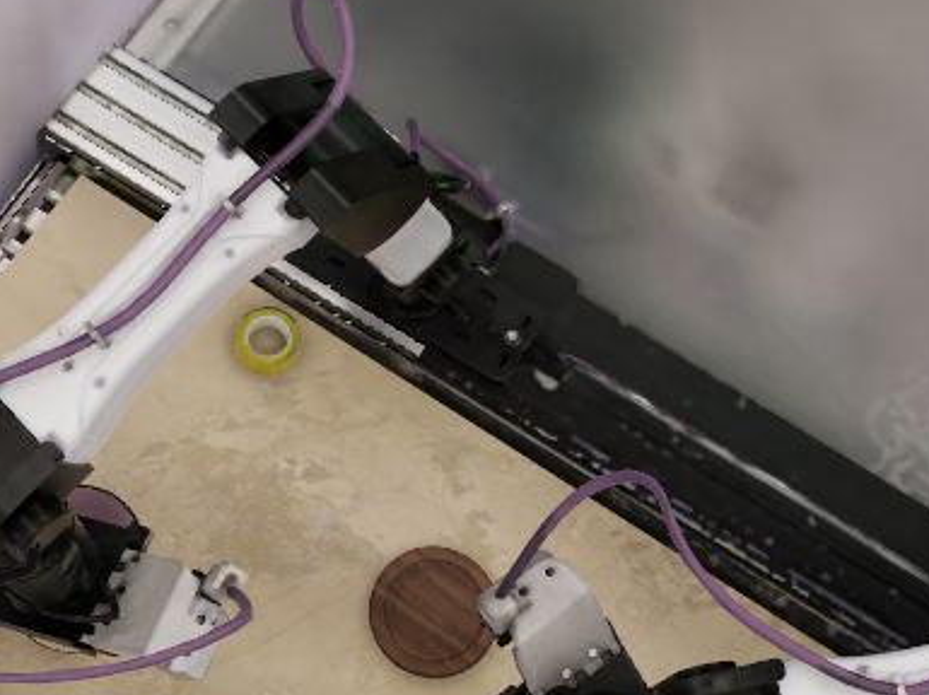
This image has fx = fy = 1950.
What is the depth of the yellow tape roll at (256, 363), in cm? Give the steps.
Physical span ~ 5.1 cm
Edges: (267, 306), (267, 376)
Span in pixels = 376 - 306 = 70 px
Depth = focal length * physical span / span in pixels = 1950 * 5.1 / 70 = 142.1 cm
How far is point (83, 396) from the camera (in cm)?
100.6
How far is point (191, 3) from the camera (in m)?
1.553
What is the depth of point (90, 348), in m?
1.009
